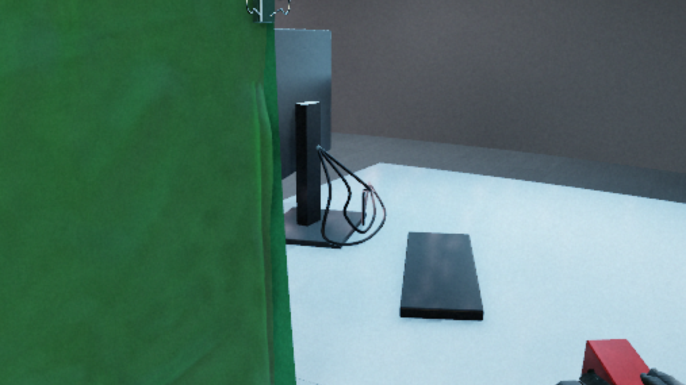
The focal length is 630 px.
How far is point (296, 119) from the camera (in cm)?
141.2
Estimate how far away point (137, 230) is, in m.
0.438
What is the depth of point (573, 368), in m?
0.870
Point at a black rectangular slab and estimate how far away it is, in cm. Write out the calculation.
Location: (425, 284)
Opposite edges: (403, 274), (477, 277)
Apparent size = √((477 - 403)² + (277 - 274)²) = 74 px
Real size ≈ 13.8 cm
Distance = focal length × real size / apparent size = 630 × 13.8 / 74 = 117.5 cm
